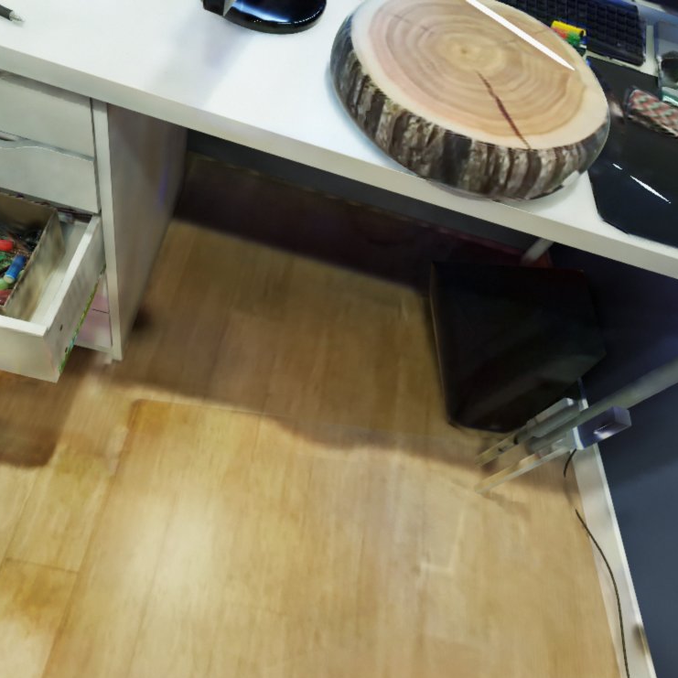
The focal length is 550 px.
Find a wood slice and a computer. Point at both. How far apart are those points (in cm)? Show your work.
Wood slice: pixel (494, 71), depth: about 67.3 cm
Computer: pixel (501, 367), depth: about 127.3 cm
Difference in the image plane: about 45.2 cm
Depth difference = 127.3 - 67.3 = 60.0 cm
Straight-line distance = sqrt(difference in the image plane^2 + depth difference^2) = sqrt(45.2^2 + 60.0^2) = 75.1 cm
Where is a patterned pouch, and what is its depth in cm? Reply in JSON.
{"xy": [667, 121], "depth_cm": 83.5}
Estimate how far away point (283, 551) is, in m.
1.134
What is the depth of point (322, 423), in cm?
129.6
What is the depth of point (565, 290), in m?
1.412
